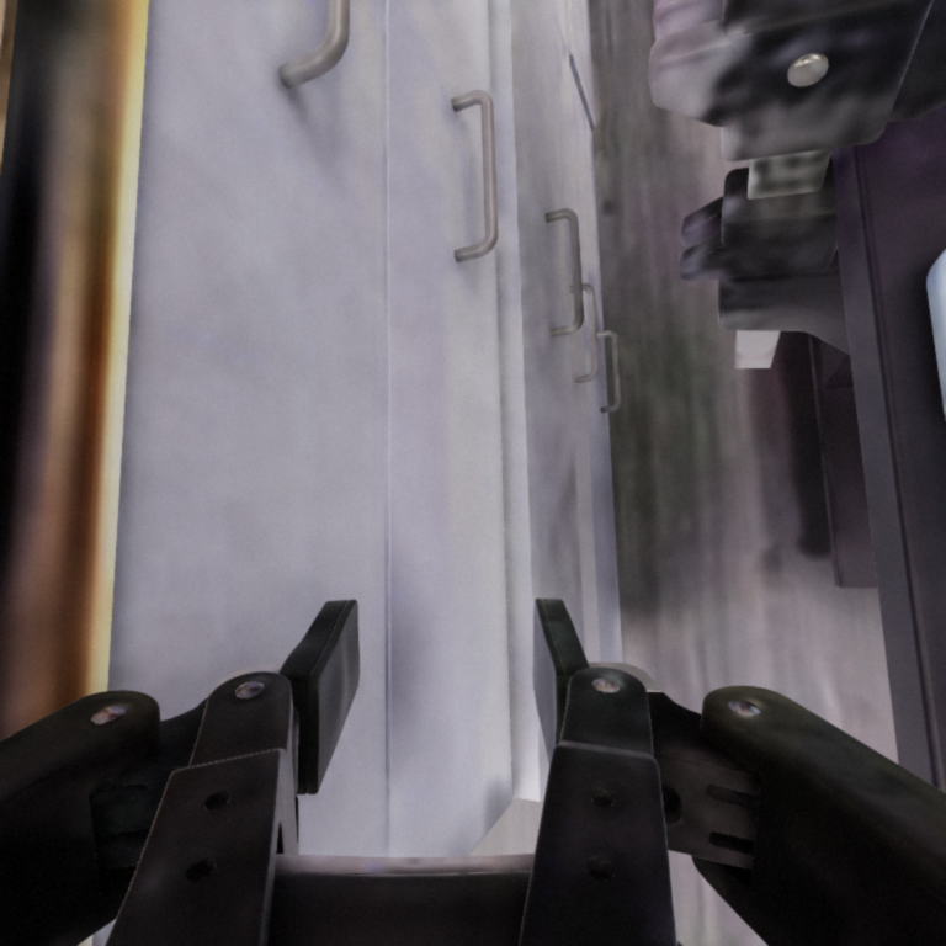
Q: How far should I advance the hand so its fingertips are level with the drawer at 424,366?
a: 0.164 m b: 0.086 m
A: a
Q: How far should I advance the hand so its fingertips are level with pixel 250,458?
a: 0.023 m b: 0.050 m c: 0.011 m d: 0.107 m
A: b
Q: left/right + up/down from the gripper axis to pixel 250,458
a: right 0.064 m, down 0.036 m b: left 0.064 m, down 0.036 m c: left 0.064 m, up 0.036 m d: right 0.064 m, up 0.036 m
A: c
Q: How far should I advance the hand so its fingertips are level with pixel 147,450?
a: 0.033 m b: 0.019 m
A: b
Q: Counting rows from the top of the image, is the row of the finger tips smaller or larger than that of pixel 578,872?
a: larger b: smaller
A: b
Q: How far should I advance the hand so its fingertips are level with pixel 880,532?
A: 0.011 m
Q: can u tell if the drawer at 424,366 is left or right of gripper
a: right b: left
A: b
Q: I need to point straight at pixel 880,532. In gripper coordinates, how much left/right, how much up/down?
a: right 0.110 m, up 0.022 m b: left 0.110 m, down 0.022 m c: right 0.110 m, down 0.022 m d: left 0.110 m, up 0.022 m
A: a
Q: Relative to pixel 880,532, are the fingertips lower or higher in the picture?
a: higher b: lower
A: b
